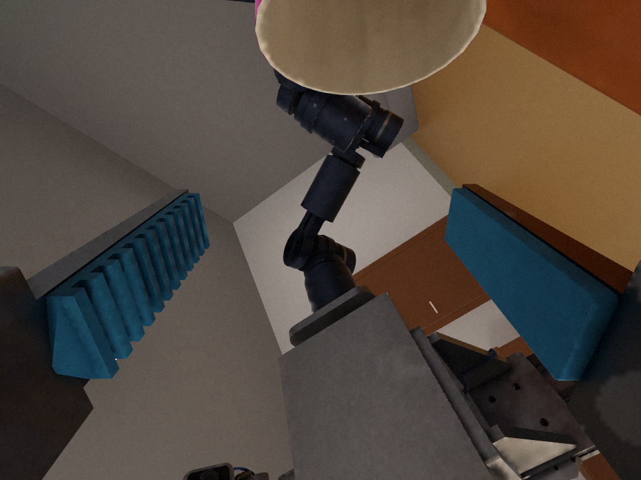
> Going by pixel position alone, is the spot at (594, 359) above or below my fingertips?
Below.
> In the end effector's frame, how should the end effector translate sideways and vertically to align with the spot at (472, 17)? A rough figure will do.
4 centimeters to the right, 5 centimeters up.
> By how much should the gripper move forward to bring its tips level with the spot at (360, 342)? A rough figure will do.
24 centimeters.
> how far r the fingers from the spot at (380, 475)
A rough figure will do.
35 centimeters.
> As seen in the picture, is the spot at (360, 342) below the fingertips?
Yes.
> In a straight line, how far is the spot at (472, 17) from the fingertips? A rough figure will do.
7 centimeters.
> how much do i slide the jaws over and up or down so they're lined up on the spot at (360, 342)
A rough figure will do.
5 centimeters to the right, 28 centimeters down.
